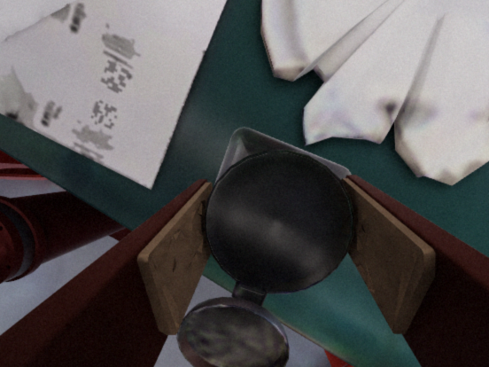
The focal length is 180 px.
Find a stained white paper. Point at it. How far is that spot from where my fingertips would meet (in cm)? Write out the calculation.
Where the fingertips would meet: pixel (276, 207), depth: about 7.1 cm
Stained white paper: pixel (89, 59), depth: about 17.1 cm
Forward = object depth - fingertip depth = 17.1 - 7.1 = 10.0 cm
Right of the fingertips: about -16.7 cm
Down from the fingertips: about -12.7 cm
Straight-line distance = sqrt(forward^2 + right^2 + down^2) = sqrt(10.0^2 + (-16.7)^2 + (-12.7)^2) = 23.2 cm
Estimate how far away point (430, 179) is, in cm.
17.7
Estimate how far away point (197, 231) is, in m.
0.052
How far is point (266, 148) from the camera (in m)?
0.079
